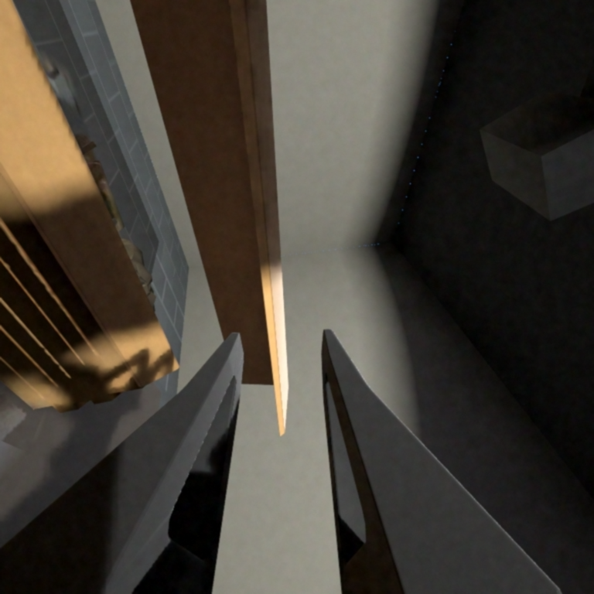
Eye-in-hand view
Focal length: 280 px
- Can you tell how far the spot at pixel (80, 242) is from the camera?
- 21.9cm
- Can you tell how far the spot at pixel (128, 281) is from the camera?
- 25.6cm
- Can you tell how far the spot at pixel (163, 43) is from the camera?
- 10.3cm
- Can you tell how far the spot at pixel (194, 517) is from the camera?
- 8.0cm
